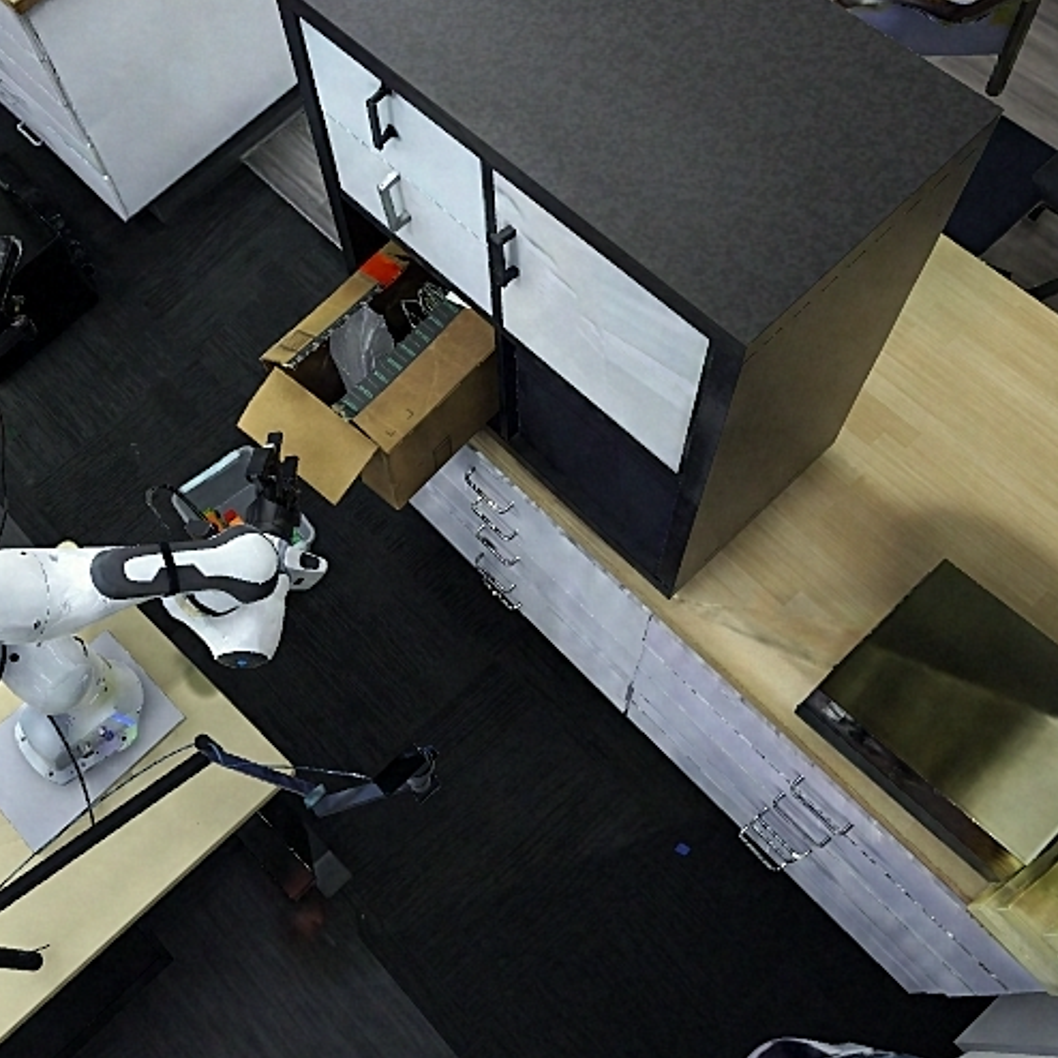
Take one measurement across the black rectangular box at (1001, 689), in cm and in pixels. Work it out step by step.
Actual size ≈ 27.1 cm
Opposite edges: (925, 779), (1047, 636)
Size in the image = √((1047 - 925)² + (779 - 636)²) = 188 px
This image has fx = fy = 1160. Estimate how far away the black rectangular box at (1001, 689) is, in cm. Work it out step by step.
Distance from the camera = focal length · actual size / size in the image = 1160 · 27.1 / 188 = 167.2 cm
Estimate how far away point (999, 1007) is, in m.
2.305
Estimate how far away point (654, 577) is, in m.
1.850
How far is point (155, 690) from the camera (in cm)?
194.7
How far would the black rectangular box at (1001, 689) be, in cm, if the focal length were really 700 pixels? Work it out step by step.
Distance from the camera = focal length · actual size / size in the image = 700 · 27.1 / 188 = 100.9 cm
